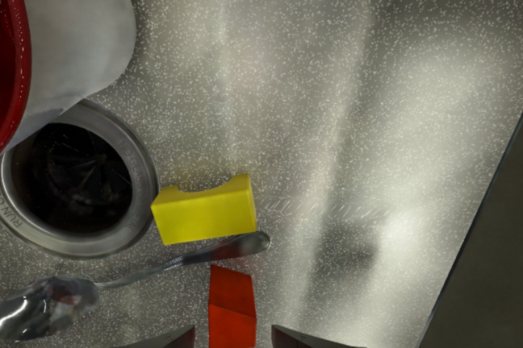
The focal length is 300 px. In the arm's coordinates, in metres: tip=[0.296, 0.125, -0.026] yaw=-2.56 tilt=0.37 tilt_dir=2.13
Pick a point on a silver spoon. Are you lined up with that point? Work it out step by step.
Silver spoon: at (64, 296)
Going straight down, the gripper lands at: (232, 287)
Offset right in the picture ≈ -0.133 m
Offset up in the picture ≈ -0.008 m
Picture right, in the arm's axes = (cos(yaw), sin(yaw)) = (cos(-2.56), sin(-2.56)) = (-0.836, -0.549)
Picture up, in the arm's axes = (-sin(yaw), cos(yaw)) = (0.549, -0.836)
Move = offset right * picture right + offset up * picture up = -0.133 * (-0.836, -0.549) + (-0.008) * (0.549, -0.836) = (0.107, 0.080) m
New position = tip + move = (0.296, 0.125) + (0.107, 0.080) = (0.403, 0.205) m
Length of the move = sqrt(0.107^2 + 0.080^2) = 0.134 m
Lined up (within 0.02 m)? 0.134 >= 0.02, so no
